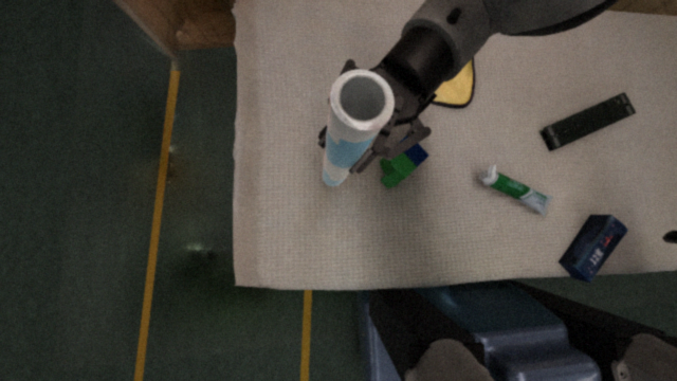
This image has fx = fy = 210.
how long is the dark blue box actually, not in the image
17.0cm
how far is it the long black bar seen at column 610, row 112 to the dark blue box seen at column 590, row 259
39.5cm
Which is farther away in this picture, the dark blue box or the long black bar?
the long black bar
